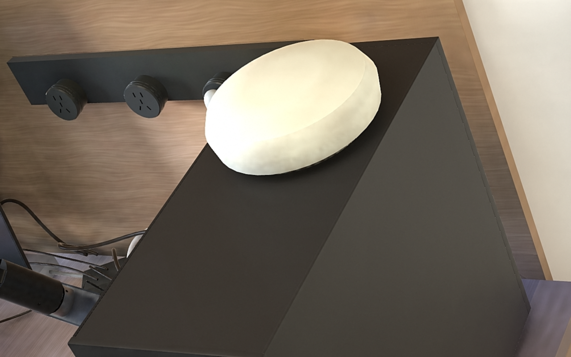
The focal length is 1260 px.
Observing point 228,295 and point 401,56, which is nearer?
point 228,295

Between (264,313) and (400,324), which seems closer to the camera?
(264,313)

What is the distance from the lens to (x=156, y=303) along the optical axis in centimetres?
113.5

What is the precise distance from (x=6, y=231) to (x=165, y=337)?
2.509ft

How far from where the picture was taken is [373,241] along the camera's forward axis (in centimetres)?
119.4

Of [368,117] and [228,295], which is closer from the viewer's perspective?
[228,295]

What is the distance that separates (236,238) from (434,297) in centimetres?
25.3

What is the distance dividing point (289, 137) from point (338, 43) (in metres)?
0.146

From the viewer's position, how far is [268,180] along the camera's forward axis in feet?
4.019

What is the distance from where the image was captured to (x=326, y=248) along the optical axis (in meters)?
1.119

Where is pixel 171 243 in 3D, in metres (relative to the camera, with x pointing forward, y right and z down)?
(1.199, -0.108, 0.062)

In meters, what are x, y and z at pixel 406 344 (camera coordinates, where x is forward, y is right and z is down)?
(1.251, 0.120, 0.165)

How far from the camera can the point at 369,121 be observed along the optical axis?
1214 mm

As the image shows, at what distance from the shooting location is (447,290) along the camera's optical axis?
52.55 inches

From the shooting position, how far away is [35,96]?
1.776 m

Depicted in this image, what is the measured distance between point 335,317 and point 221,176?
0.212 metres

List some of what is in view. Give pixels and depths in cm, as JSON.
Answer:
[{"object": "cream rounded disc", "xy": [256, 129], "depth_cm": 119.8}, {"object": "cable", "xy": [113, 240], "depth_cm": 185.5}]

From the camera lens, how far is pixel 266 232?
1.160 meters
